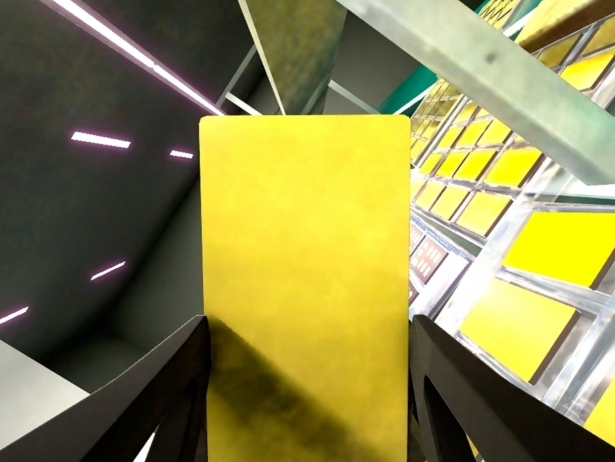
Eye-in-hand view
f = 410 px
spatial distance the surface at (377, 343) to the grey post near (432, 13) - 32.9 centimetres.
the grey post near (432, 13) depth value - 34.1 centimetres.
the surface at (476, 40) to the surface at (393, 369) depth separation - 23.4 centimetres.
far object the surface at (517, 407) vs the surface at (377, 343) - The surface at (377, 343).
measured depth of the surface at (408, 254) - 10.6 centimetres.
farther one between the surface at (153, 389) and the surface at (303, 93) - The surface at (303, 93).
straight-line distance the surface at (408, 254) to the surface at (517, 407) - 4.8 centimetres.
